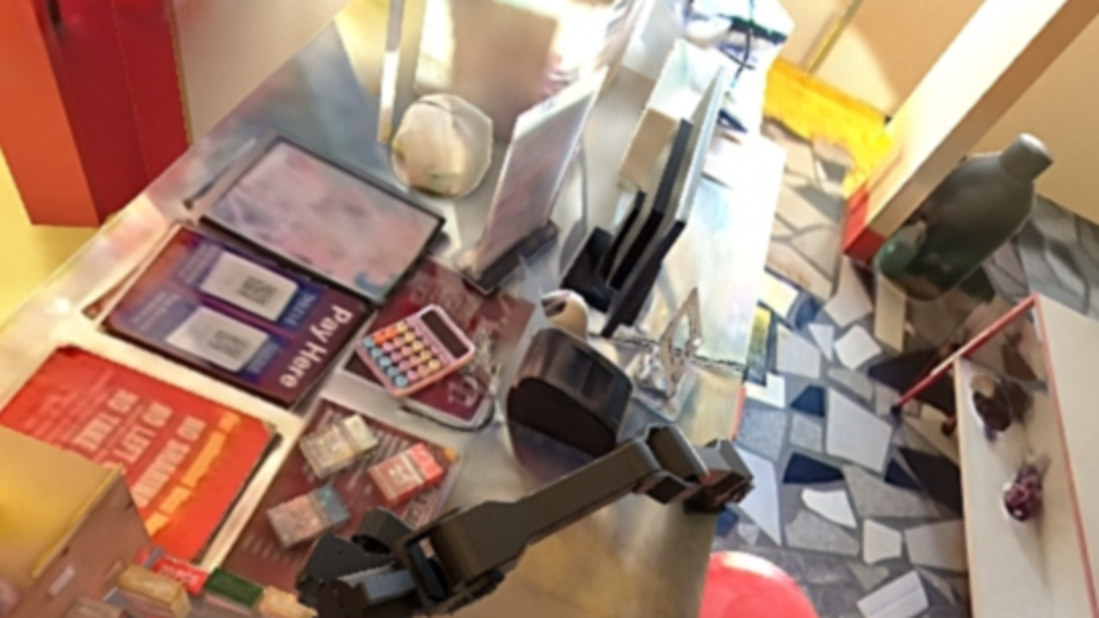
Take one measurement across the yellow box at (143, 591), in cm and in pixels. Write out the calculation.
Real size ≈ 8.4 cm
Opposite edges: (115, 581), (190, 608)
Size in the image = √((190 - 115)² + (608 - 581)²) = 80 px
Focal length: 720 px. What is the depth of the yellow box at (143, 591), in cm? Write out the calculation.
Depth = focal length · real size / size in the image = 720 · 8.4 / 80 = 75.6 cm
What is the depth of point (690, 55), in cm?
149.8
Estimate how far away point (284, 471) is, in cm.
94.3
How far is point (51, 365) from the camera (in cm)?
90.5
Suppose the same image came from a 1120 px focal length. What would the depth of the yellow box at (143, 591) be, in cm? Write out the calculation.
Depth = focal length · real size / size in the image = 1120 · 8.4 / 80 = 117.6 cm
